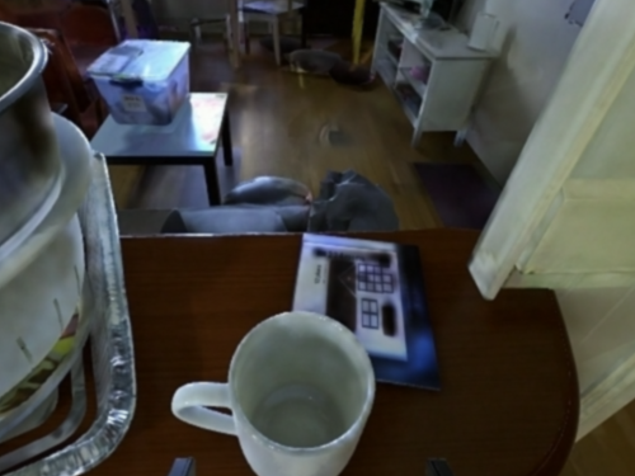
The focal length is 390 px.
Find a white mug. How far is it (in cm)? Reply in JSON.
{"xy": [316, 367], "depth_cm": 28.4}
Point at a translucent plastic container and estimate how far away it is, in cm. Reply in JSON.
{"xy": [154, 66], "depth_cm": 173.7}
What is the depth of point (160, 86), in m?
1.683
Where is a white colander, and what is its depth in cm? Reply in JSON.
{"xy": [0, 320], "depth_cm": 21.7}
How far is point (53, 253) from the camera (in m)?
0.246
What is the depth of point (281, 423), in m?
0.285
